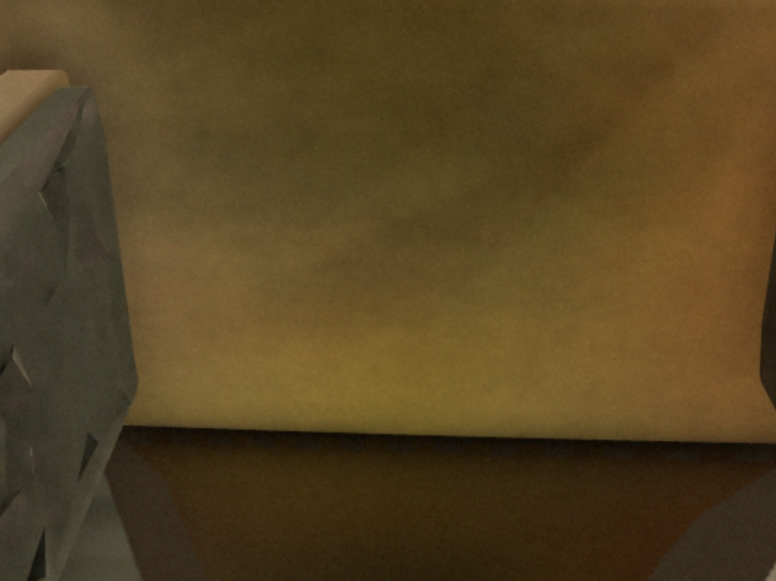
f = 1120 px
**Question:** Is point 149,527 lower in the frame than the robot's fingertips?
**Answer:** Yes.

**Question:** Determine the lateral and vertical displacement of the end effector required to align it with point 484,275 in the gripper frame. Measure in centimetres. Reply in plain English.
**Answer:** To center point 484,275 on the tool axis, the gripper moves 0.4 centimeters right and 1.2 centimeters down.

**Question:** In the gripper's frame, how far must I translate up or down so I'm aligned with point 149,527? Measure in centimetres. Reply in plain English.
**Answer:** The gripper's vertical error to point 149,527, expressed in its own frame, is 4.1 centimeters down.

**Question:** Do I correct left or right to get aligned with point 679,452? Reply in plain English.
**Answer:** Measured against the claw, point 679,452 lies right.

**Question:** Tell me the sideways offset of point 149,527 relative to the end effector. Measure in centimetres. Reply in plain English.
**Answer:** Seen from the wrist camera, point 149,527 is offset from the fingertips by 3.1 centimeters left.

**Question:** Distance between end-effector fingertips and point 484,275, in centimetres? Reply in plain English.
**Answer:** The distance from the fingertips to point 484,275 is 2.3 centimeters.

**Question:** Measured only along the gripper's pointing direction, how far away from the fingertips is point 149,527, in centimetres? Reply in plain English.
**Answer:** The remaining forward travel before the fingers are even with point 149,527 is 2.0 centimeters.

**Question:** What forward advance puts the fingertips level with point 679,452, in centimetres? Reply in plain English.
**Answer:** For the fingertips to be even with point 679,452, the arm must advance 3.0 centimeters.

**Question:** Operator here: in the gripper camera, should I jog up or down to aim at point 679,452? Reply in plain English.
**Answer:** To point straight at point 679,452, the robot's hand shifts in its camera picture down.

